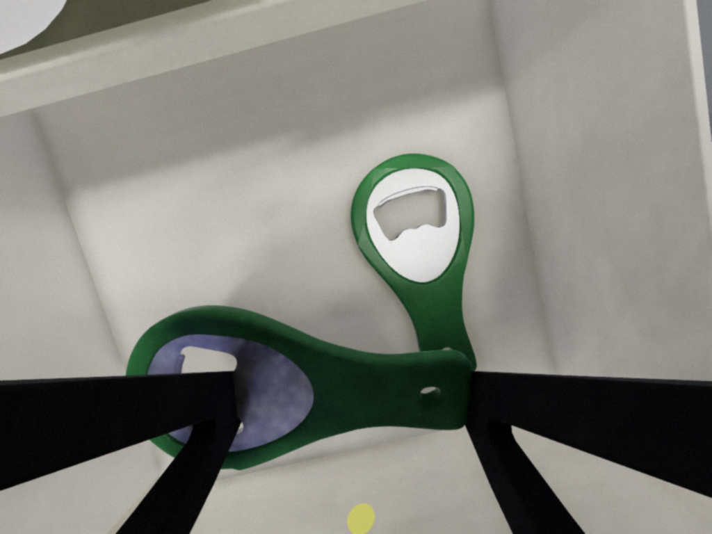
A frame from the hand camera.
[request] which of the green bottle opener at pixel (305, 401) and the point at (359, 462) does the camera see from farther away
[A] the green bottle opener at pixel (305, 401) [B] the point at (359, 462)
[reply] B
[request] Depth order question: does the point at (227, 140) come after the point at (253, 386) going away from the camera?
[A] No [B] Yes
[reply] B
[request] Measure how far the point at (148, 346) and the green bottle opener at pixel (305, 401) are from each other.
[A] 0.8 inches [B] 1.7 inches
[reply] B
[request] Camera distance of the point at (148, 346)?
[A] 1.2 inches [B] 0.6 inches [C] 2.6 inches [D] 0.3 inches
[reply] C
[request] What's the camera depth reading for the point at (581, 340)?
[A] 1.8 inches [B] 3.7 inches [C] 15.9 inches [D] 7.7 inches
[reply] B
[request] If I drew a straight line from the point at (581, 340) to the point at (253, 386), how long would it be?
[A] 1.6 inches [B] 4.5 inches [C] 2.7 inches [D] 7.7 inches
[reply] B
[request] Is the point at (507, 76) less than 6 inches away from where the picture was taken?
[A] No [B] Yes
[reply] B
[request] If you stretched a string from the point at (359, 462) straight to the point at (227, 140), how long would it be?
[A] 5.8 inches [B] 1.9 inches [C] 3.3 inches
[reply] A
